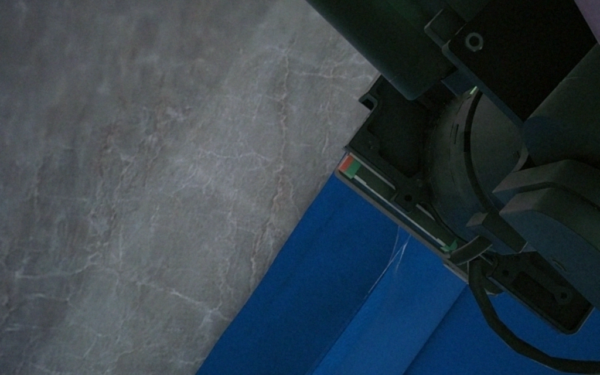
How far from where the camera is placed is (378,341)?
52.5 cm

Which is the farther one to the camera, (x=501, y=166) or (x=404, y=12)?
(x=501, y=166)

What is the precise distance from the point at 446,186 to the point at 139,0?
30.7 cm

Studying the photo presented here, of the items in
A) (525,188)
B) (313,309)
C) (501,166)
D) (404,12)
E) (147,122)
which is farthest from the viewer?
(147,122)

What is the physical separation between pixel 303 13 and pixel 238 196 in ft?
0.328

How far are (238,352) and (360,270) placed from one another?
0.225 feet

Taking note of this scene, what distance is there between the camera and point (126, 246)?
0.614 metres

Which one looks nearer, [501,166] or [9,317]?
[501,166]

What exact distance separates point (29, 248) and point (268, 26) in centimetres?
16.2

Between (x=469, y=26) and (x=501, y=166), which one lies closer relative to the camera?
(x=469, y=26)

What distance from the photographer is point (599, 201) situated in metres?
0.243

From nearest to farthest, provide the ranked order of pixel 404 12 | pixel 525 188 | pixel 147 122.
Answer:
pixel 525 188
pixel 404 12
pixel 147 122

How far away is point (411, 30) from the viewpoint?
0.311 meters

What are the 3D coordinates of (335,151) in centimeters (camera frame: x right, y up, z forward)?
(1.7, 1.8, 61.7)

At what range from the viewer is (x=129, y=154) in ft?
2.057

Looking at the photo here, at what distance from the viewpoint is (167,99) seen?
63.3 centimetres

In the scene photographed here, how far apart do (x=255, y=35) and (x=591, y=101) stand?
0.406 metres

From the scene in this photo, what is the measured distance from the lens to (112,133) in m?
0.631

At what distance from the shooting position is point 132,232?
2.021 ft

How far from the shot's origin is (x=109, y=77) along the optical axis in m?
0.639

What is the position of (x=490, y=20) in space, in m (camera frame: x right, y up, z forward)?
(0.043, 0.038, 0.289)

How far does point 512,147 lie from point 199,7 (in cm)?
35.2

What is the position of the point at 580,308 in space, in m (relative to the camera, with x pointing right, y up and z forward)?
(0.093, -0.040, 0.418)
